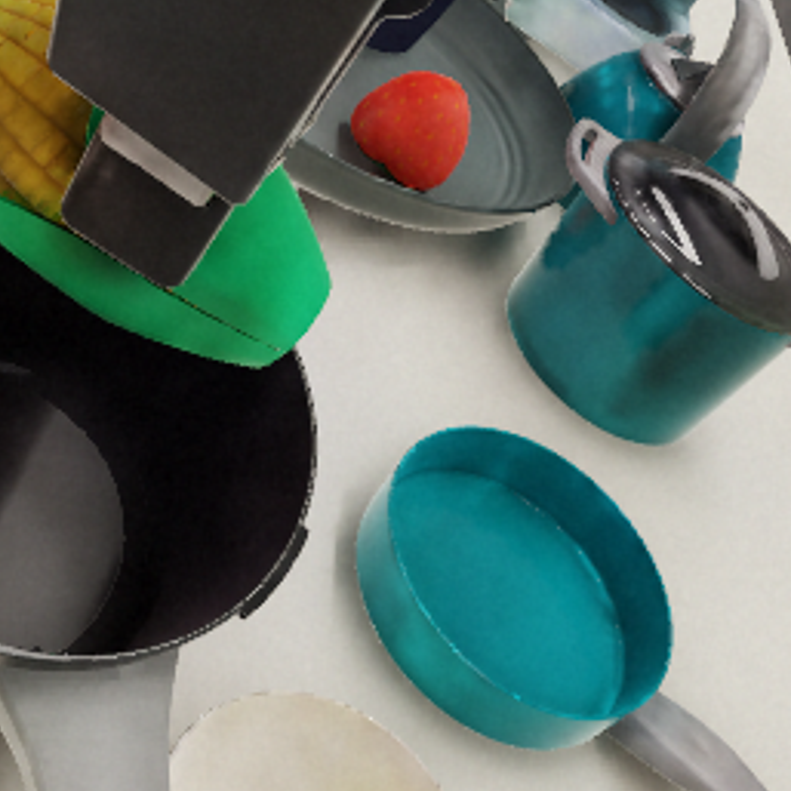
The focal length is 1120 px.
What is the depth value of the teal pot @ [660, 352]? 452 mm
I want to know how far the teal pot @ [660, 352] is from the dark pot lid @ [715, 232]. 54 mm
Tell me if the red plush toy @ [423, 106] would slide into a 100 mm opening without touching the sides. yes
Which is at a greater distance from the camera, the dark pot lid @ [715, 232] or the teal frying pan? the dark pot lid
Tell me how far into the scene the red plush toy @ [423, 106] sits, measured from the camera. 486 mm
